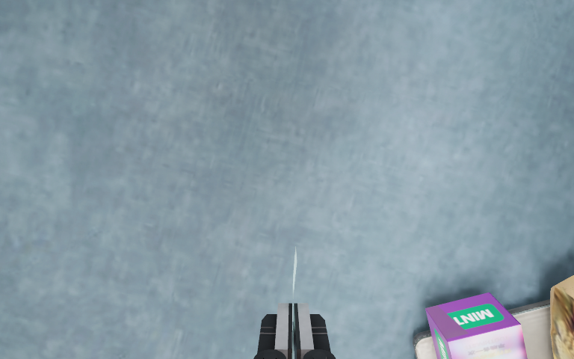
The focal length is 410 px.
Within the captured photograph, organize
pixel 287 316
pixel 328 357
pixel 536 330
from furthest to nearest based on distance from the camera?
pixel 536 330, pixel 287 316, pixel 328 357

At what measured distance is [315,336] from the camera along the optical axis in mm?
169

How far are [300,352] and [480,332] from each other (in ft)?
0.68

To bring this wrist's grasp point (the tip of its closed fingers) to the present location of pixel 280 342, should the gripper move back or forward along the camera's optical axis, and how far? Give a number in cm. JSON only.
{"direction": "back", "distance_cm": 2.7}

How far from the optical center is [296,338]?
16.1 centimetres

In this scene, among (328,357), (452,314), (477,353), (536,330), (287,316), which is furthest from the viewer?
(536,330)

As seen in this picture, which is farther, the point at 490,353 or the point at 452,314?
the point at 452,314

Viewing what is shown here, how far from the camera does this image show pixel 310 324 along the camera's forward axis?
0.17 meters

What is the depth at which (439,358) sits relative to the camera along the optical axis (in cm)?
34.6

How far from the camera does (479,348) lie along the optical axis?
30.3 centimetres

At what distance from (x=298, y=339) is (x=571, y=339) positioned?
0.27 metres

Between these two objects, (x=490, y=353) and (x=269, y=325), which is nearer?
(x=269, y=325)

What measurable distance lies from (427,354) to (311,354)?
0.25m

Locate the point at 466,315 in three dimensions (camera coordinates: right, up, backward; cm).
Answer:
(14.2, -10.8, -32.2)

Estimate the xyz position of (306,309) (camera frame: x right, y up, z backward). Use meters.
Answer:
(0.009, -0.058, -0.182)

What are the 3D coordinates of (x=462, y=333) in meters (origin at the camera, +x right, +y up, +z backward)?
(0.132, -0.116, -0.305)

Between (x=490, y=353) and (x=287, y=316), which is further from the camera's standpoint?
(x=490, y=353)

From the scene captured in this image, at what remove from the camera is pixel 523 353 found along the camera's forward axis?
0.30 meters

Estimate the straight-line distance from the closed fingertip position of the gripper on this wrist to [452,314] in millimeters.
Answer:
196

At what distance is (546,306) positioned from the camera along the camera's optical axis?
0.34m

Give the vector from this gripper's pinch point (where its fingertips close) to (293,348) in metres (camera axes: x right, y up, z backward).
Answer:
(0.000, -0.011, -0.005)

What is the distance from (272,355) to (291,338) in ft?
0.05

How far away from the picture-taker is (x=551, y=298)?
0.34m

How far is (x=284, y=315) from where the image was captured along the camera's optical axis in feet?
0.58

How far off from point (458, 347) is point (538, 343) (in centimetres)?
10.2
